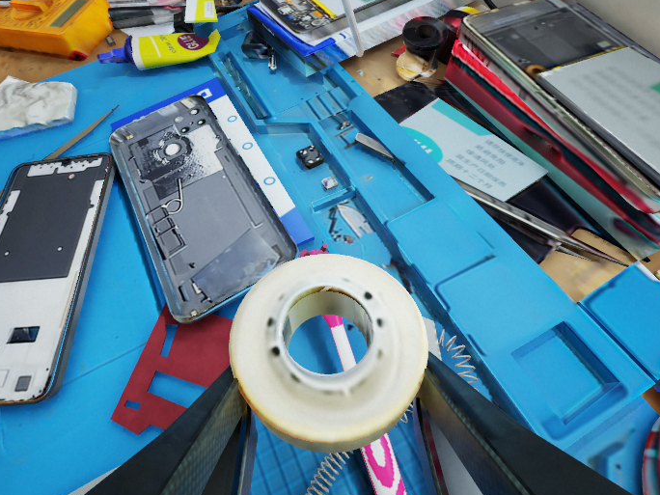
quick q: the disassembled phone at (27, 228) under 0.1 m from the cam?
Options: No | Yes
No
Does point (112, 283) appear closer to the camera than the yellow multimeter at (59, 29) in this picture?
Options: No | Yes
Yes
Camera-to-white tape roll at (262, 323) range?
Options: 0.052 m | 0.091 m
0.091 m
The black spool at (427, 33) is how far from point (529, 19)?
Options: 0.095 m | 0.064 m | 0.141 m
0.064 m
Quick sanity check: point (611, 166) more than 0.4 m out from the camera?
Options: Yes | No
No
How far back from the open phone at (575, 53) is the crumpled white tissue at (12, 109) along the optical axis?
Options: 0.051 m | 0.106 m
0.051 m
